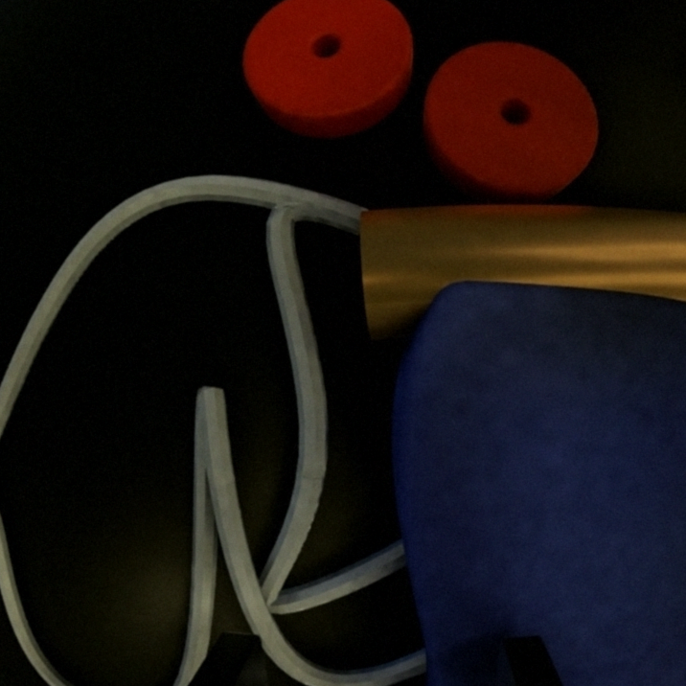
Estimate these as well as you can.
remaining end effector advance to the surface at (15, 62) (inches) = 1
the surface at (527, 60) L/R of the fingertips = right
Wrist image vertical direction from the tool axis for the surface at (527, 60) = up
